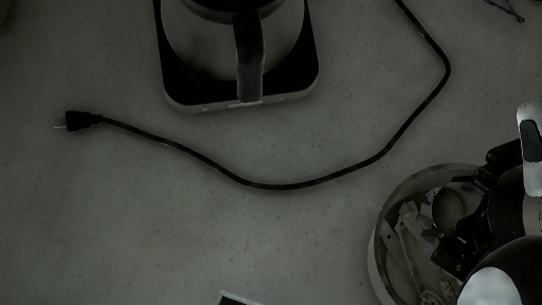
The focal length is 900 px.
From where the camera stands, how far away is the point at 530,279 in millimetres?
496

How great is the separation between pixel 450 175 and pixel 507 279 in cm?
43.2

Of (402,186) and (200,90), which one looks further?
(200,90)

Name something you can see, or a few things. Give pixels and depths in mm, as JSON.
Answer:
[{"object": "power cord", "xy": [80, 119], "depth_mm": 991}, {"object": "spoons", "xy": [412, 216], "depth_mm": 988}, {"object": "steel carafe", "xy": [217, 38], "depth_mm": 888}]

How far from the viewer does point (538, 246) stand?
0.515 metres

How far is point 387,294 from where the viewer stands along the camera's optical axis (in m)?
0.901

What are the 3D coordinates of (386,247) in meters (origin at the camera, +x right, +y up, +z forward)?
(0.127, -0.104, 0.983)

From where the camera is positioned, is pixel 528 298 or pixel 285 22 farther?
pixel 285 22

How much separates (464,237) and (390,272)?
228mm

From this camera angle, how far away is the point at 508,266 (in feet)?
1.671

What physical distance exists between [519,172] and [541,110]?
7.2cm

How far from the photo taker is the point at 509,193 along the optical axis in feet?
2.220

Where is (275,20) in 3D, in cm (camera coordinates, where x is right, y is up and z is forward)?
(0.5, 12.9, 88.4)

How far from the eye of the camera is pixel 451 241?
2.536 ft

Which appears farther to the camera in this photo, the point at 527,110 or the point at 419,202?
the point at 419,202

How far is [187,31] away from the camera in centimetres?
90.4

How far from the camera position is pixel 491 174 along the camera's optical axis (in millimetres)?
790

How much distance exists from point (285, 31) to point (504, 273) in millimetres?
473
